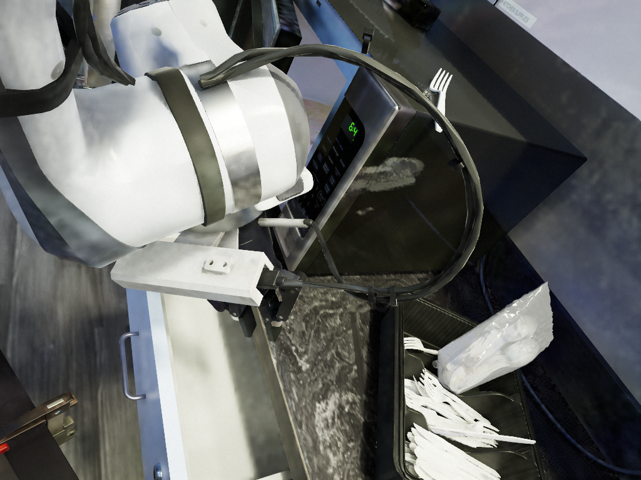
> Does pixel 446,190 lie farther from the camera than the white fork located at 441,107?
yes
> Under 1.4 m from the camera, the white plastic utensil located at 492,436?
yes
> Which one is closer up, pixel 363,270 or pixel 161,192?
I'd say pixel 161,192.
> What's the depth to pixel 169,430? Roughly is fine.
Somewhere near 0.50 m.
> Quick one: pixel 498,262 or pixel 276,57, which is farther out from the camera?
Pixel 498,262 lies farther out.
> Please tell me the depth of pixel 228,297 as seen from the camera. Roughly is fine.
Approximately 0.32 m.
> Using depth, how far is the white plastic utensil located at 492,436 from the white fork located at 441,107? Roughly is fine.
The distance is about 0.46 m.
